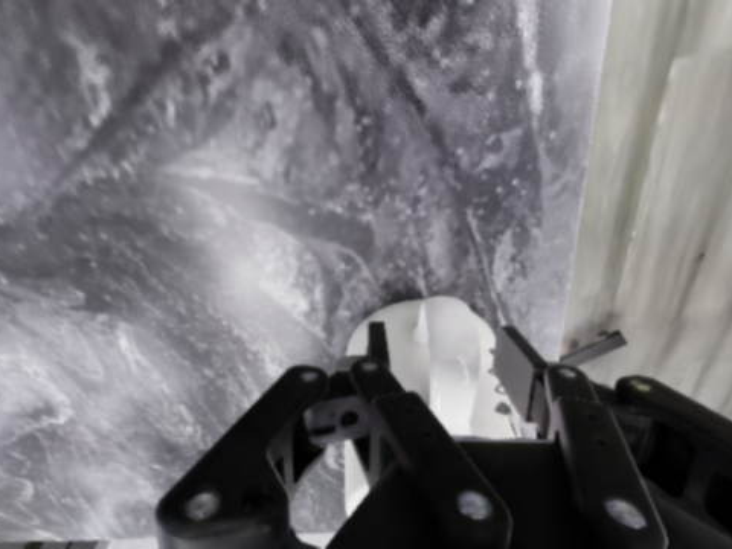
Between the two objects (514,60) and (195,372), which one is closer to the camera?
(514,60)

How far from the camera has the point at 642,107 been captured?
1077mm

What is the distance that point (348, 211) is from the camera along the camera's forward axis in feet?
0.672

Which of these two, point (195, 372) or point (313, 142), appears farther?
point (195, 372)

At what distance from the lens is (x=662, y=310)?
1512 millimetres

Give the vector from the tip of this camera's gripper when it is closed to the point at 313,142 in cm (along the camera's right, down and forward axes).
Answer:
(-5.7, -9.2, 1.5)

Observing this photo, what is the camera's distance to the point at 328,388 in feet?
0.375

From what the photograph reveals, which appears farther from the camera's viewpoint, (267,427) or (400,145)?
(400,145)

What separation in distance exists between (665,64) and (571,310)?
851 mm

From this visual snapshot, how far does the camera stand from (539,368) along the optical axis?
0.128 meters

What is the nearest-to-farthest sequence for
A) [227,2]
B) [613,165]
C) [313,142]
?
[227,2], [313,142], [613,165]

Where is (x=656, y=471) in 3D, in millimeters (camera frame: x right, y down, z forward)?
(82, 56, 112)

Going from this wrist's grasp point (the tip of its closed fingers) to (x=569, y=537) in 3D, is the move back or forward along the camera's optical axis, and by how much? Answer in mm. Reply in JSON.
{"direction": "back", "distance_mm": 100}

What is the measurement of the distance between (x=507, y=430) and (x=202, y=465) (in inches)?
5.79

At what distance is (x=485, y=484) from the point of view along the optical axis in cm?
7.0

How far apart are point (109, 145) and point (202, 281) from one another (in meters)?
0.087

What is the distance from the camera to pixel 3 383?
30.5 cm

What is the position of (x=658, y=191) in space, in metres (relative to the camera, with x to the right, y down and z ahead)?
(0.906, -0.258, 1.222)

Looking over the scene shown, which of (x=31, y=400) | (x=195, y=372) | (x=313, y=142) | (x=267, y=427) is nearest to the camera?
(x=267, y=427)

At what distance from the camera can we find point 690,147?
3.738 feet

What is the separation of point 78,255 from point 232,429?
0.663 feet

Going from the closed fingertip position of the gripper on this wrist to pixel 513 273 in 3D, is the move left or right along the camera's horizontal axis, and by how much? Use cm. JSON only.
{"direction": "right", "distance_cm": 5.4}

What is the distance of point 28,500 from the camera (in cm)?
44.0

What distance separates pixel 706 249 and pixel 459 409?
1.642 m

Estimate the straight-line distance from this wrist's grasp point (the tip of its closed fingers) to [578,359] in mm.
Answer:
1653

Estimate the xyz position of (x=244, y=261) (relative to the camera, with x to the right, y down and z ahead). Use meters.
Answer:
(-0.072, -0.008, 0.226)
